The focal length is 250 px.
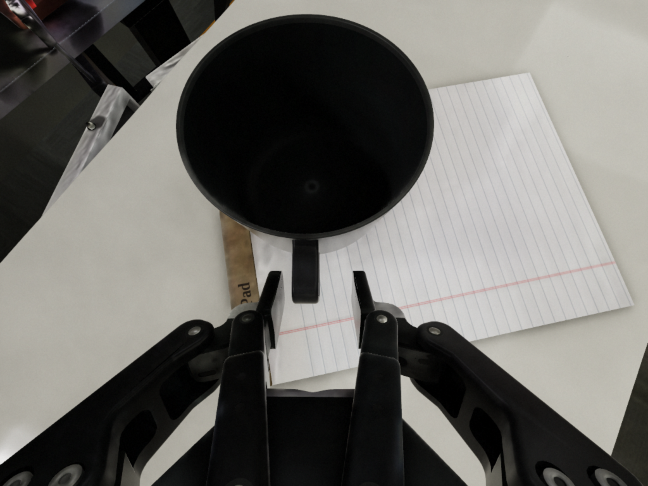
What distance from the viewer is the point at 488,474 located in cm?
7.1

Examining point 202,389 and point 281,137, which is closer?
point 202,389

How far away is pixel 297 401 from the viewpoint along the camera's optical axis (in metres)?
0.071

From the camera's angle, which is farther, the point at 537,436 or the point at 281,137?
the point at 281,137

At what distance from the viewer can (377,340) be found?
0.089 meters

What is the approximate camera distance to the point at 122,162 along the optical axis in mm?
221

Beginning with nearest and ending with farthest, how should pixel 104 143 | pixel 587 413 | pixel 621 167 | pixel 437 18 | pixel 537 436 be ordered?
pixel 537 436
pixel 587 413
pixel 621 167
pixel 437 18
pixel 104 143

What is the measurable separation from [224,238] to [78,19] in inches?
13.75

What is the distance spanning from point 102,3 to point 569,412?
2.016ft

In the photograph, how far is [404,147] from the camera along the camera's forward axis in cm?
15.8

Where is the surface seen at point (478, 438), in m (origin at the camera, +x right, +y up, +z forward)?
(0.047, -0.060, 0.078)

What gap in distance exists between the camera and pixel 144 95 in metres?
1.381

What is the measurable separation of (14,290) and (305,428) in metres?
0.272

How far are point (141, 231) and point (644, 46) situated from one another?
50.2 cm

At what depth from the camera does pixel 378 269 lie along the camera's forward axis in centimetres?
19.6

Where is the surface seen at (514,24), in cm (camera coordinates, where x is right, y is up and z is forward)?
(19.1, 21.9, 25.4)

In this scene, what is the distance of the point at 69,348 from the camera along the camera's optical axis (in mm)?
189
